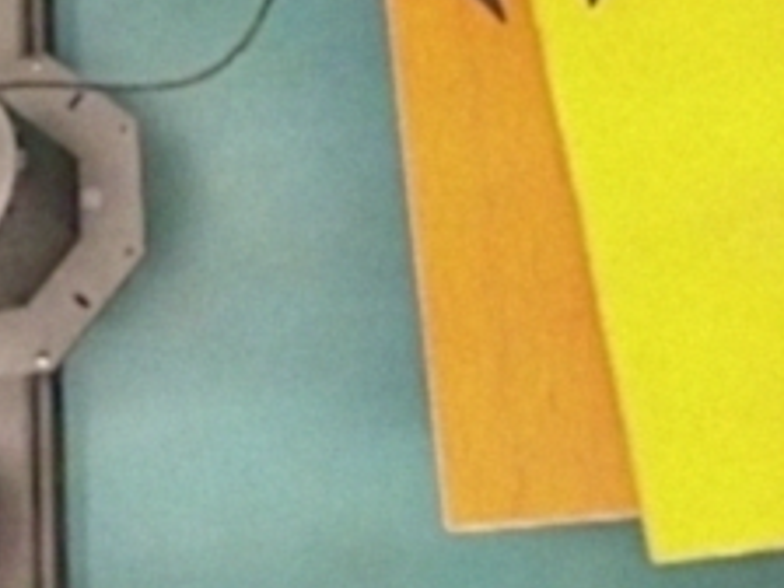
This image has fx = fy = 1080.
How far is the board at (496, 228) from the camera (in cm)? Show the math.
Physical size ≈ 7.7 cm
Opposite edges: (416, 238), (580, 219)
Apparent size = √((580 − 416)² + (238 − 219)²) = 165 px
Distance from the camera = focal length × physical size ÷ apparent size = 1080 × 7.7 ÷ 165 = 50.4 cm
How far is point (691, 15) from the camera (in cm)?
51.8
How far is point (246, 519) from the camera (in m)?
0.613
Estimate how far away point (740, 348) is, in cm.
46.9
